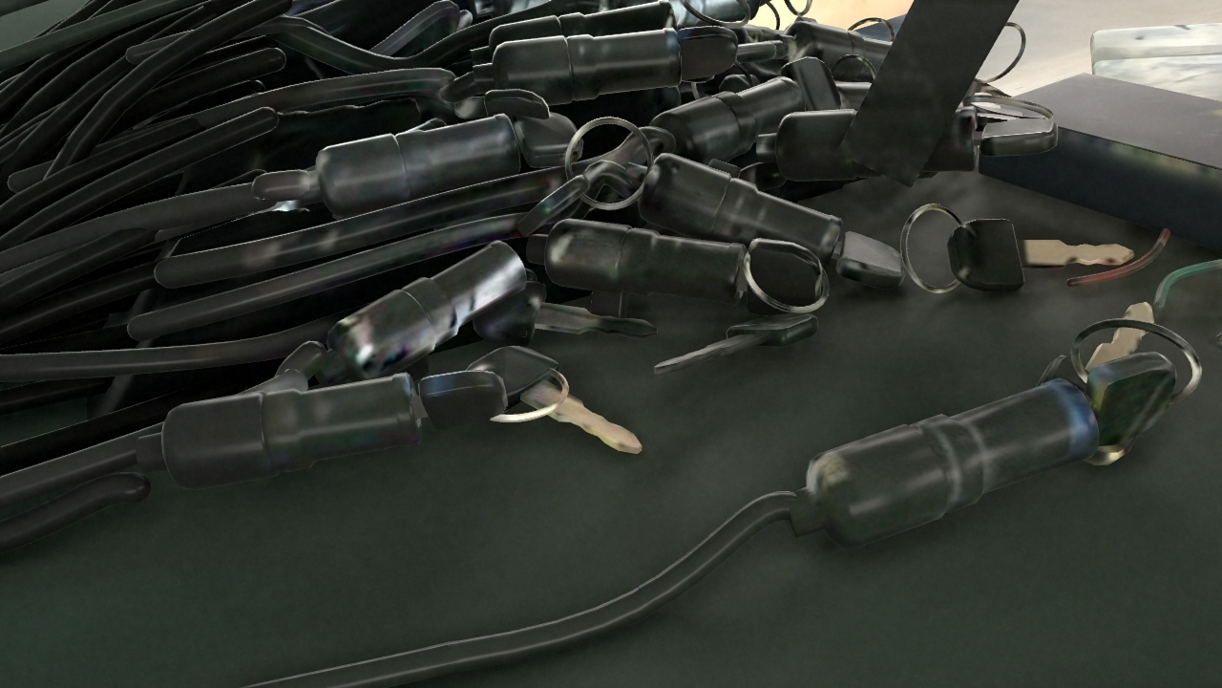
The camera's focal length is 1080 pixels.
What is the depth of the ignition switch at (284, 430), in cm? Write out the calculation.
Actual span: about 6.4 cm
Edge pixels: (136, 456), (413, 408)
Span in pixels = sqrt((413 - 136)^2 + (456 - 408)^2) = 281 px
Depth = focal length * actual span / span in pixels = 1080 * 6.4 / 281 = 24.6 cm
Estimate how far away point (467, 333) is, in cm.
32.1
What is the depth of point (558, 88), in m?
0.332
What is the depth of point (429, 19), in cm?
37.4
